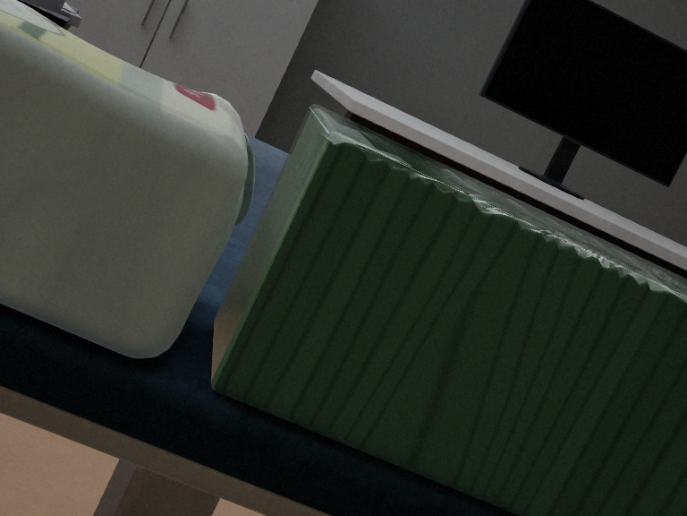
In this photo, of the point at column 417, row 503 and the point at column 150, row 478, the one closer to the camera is the point at column 417, row 503.
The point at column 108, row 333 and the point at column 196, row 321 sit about 81 millimetres from each other.
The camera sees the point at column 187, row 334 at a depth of 402 millimetres.
